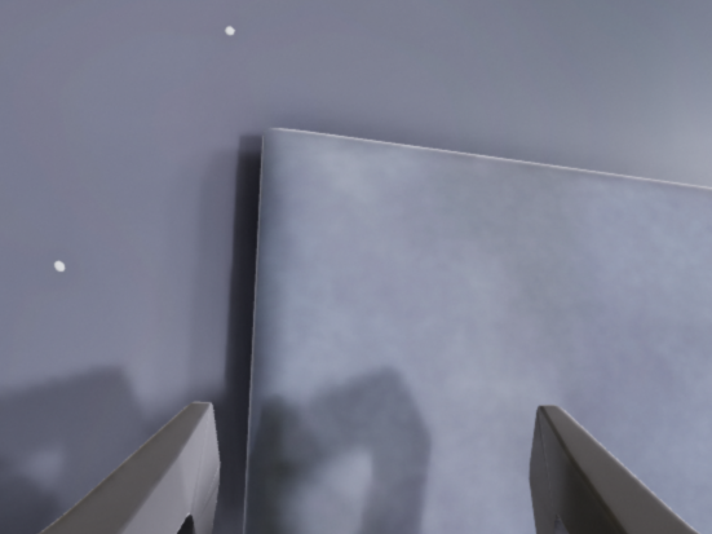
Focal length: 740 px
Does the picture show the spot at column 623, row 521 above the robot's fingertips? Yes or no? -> No.
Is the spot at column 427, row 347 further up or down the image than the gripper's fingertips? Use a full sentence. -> The spot at column 427, row 347 is further up in the image.
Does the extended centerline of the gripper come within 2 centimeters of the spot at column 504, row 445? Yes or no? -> no
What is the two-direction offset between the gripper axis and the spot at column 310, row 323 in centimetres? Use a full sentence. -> The alignment correction needed for the spot at column 310, row 323 in the gripper's own frame is 1.1 centimeters to the left and 0.1 centimeters up.
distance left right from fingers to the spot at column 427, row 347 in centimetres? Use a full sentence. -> The lateral offset of the spot at column 427, row 347 from the gripper fingertips is 0.9 centimeters to the right.
